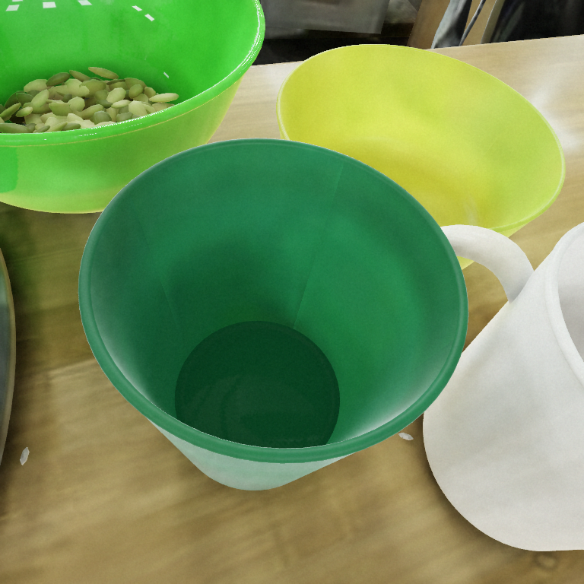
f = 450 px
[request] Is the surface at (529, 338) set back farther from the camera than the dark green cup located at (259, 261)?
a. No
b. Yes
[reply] a
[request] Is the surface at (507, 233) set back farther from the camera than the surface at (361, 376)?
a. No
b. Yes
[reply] b
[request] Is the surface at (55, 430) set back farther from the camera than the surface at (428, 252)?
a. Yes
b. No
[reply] a
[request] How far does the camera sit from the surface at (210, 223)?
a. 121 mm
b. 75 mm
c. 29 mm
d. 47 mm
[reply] a
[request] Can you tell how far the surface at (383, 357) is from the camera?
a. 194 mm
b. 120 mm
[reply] b
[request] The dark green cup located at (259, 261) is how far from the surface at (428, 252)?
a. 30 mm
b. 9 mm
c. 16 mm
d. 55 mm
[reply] d
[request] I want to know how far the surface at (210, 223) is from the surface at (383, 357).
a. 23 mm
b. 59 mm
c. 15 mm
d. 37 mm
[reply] b
